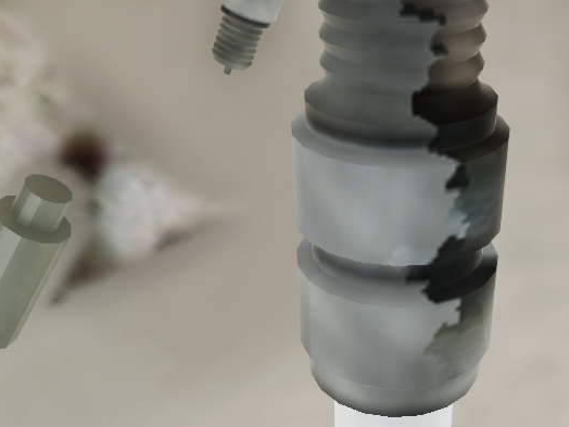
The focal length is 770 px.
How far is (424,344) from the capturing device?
2.49 inches

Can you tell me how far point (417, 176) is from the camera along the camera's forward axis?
5.7 cm

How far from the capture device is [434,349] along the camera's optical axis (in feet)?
0.209

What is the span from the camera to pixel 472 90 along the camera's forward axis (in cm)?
5.9

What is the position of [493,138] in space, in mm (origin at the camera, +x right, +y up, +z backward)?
(17, 6, -60)

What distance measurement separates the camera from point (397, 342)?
6.3 centimetres

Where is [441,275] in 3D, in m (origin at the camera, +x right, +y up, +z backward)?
(0.013, -0.005, -0.063)

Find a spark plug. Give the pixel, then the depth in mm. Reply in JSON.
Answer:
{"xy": [439, 175], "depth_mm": 57}

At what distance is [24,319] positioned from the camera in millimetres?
288

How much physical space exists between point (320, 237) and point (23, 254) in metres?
0.221

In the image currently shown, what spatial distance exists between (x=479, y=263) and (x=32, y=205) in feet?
0.720

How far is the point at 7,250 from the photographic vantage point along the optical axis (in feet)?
0.866

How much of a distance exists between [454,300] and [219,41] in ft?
0.633

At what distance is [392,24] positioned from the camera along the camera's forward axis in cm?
5.4

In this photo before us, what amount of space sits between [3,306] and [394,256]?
24.0 centimetres

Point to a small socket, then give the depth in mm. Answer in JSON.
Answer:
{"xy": [9, 253], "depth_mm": 264}
